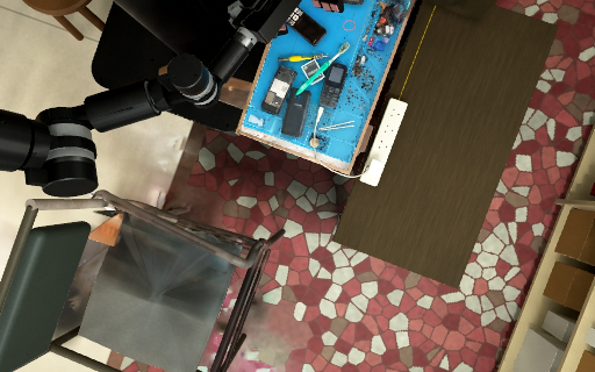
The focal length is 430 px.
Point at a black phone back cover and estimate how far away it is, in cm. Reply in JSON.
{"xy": [296, 123], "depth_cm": 109.7}
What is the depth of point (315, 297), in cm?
186.8
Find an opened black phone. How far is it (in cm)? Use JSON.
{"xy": [277, 91], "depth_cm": 110.6}
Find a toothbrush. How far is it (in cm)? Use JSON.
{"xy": [305, 86], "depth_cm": 109.2}
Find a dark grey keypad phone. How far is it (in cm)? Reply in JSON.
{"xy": [332, 88], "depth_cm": 108.4}
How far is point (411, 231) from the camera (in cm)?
127.8
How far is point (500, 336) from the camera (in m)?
1.799
